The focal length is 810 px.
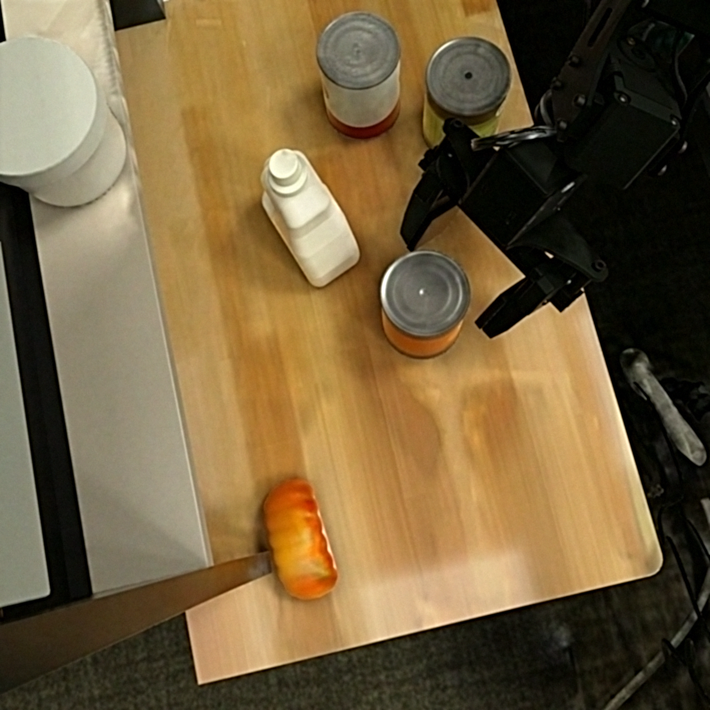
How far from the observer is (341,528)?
1.407 ft

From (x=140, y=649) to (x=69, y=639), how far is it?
87.0cm

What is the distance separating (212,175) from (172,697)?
0.709m

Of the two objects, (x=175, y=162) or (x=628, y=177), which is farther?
(x=175, y=162)

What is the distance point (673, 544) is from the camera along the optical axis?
692mm

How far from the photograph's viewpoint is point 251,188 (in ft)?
1.538

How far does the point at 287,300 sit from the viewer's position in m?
0.455

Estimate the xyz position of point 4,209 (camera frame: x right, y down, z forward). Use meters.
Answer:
(-0.140, -0.058, 0.323)

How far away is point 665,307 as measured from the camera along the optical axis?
1010 mm

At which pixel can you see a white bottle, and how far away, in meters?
[320, 228], 0.402 meters

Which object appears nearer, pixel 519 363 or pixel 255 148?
pixel 519 363

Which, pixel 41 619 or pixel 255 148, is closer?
pixel 41 619

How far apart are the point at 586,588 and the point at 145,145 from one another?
350 mm

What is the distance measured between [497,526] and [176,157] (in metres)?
0.278

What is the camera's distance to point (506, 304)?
0.382 metres

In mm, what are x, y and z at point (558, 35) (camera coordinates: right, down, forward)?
(275, -430, 1089)

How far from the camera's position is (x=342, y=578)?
0.424m

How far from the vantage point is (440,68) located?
1.350 ft
